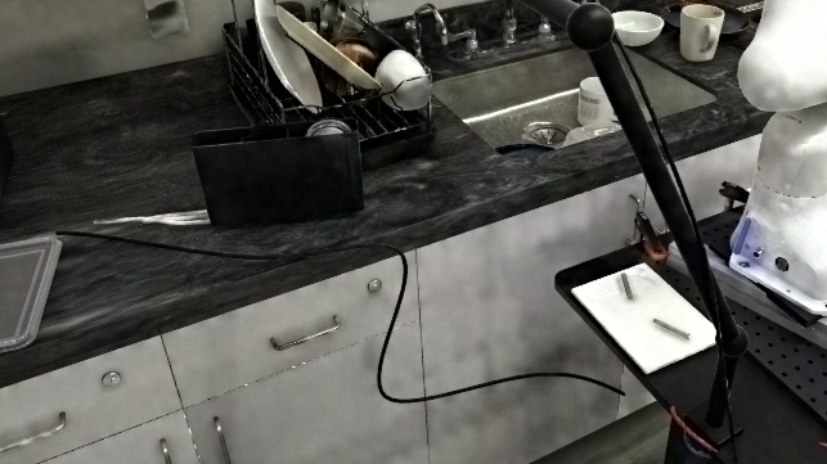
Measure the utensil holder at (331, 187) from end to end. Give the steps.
Actual span ≈ 24.2 cm
Edges: (199, 179), (361, 164)
Span in pixels = √((361 − 199)² + (179 − 164)²) = 163 px
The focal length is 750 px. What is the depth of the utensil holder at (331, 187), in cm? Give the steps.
Distance from the camera = focal length × actual span / span in pixels = 750 × 24.2 / 163 = 111.3 cm
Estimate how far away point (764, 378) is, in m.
1.074
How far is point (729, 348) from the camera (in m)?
0.906
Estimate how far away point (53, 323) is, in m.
1.013
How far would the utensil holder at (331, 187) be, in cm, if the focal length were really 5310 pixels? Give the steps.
Distance from the camera = focal length × actual span / span in pixels = 5310 × 24.2 / 163 = 788.4 cm
